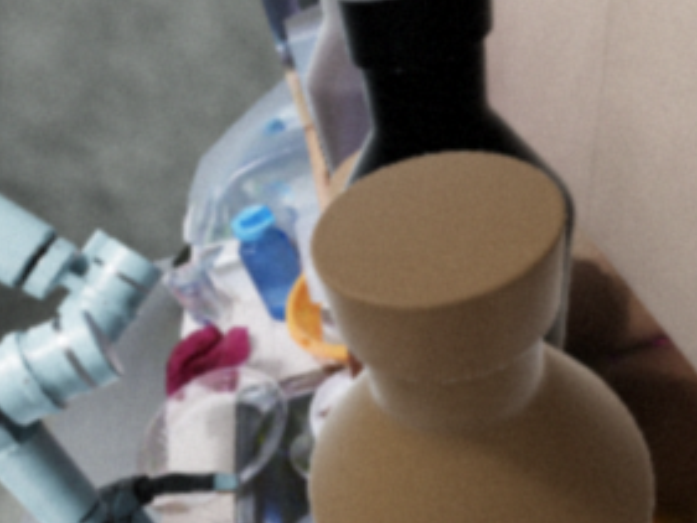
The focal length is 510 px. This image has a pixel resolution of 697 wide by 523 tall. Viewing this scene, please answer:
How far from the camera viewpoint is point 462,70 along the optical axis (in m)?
0.135

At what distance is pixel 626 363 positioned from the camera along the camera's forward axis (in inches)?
12.14

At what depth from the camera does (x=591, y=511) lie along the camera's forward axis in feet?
0.277

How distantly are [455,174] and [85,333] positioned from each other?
0.374 m

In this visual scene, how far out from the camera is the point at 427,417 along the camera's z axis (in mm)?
78

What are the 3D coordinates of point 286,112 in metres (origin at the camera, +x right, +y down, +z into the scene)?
(-0.124, -0.291, 1.113)

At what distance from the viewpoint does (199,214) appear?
110.4cm

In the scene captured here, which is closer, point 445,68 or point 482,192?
point 482,192

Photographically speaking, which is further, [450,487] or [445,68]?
[445,68]

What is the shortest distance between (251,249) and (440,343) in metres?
0.877

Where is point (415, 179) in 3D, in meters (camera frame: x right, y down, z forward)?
(0.010, -0.012, 0.081)

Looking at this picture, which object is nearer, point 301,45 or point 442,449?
point 442,449

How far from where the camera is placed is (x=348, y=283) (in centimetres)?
6.6

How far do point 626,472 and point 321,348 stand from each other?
0.730 metres

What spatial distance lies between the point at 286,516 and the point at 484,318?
859 mm

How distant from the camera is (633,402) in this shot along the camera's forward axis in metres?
0.286

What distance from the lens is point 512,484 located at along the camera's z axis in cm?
8.1
